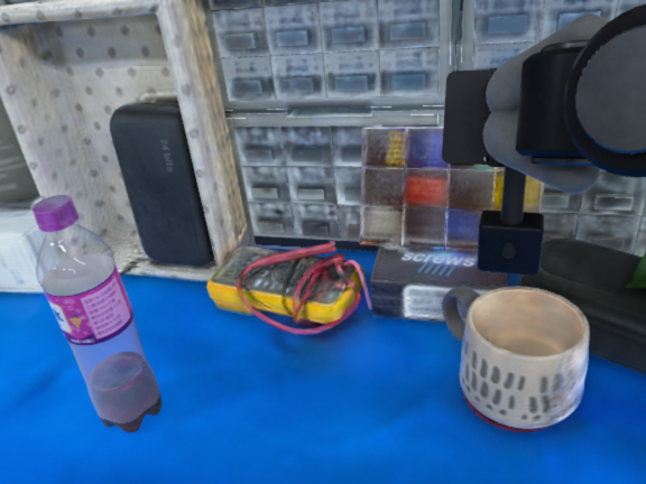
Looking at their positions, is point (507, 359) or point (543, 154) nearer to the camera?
point (543, 154)

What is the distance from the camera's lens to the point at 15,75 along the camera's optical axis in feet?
2.09

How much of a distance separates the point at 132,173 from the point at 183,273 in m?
0.15

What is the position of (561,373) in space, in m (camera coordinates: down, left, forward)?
(0.101, -0.183, 0.436)

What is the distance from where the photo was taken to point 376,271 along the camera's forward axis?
2.000 feet

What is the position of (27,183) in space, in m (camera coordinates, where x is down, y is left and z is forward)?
(-0.084, 0.421, 0.772)

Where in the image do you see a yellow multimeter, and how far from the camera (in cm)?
(247,279), 63.7 cm

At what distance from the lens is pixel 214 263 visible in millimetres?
723

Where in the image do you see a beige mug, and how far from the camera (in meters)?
(522, 364), 0.432 meters

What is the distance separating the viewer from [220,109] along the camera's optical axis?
25.69 inches

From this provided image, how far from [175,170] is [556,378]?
1.464 feet

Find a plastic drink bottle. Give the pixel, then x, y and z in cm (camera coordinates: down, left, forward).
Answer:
[99,351], at (9.2, 18.8, 45.7)

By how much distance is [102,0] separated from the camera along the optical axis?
549 millimetres

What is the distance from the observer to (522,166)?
0.31 metres

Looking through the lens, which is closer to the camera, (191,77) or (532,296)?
(532,296)

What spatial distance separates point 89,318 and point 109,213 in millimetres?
399

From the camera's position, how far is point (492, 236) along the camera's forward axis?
0.39 m

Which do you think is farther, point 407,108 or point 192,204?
point 192,204

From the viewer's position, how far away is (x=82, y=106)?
2.350ft

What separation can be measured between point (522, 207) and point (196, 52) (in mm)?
384
